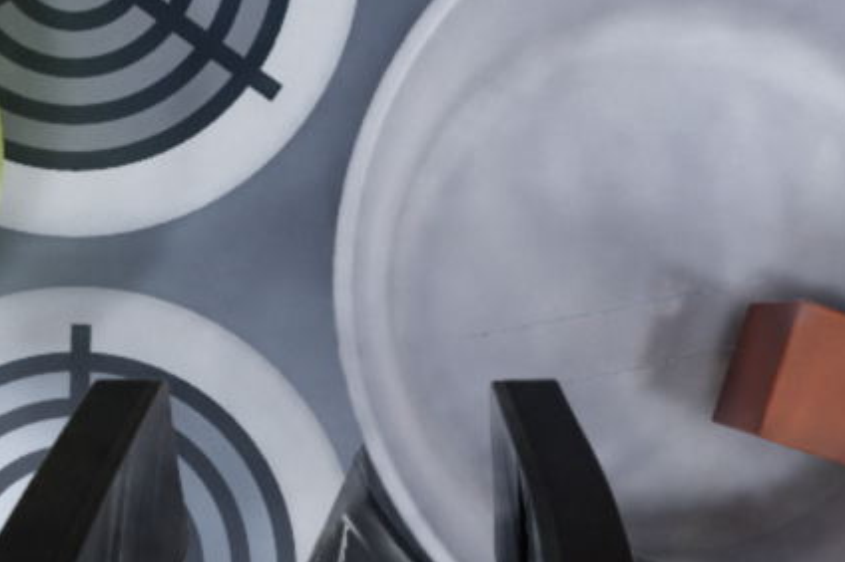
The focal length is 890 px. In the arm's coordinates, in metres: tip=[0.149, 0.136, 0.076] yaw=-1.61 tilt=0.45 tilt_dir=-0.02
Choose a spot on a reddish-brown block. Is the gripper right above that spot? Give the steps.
Reddish-brown block: at (812, 395)
Where the gripper would land: (359, 425)
Gap right in the image ≈ 0.077 m
Gap up in the image ≈ 0.002 m
Image right, in the arm's axes = (cos(yaw), sin(yaw)) = (cos(-1.61), sin(-1.61)) = (-0.039, -0.999)
Image up, in the arm's axes = (-sin(yaw), cos(yaw)) = (0.999, -0.039)
Move = gap right * image right + gap up * image up = 0.077 * (-0.039, -0.999) + 0.002 * (0.999, -0.039) = (-0.001, -0.077) m
New position = tip + move = (0.149, 0.136) + (-0.001, -0.077) = (0.148, 0.059) m
Length of the move = sqrt((-0.001)^2 + (-0.077)^2) = 0.077 m
Lined up (within 0.02 m)? 0.077 >= 0.02, so no
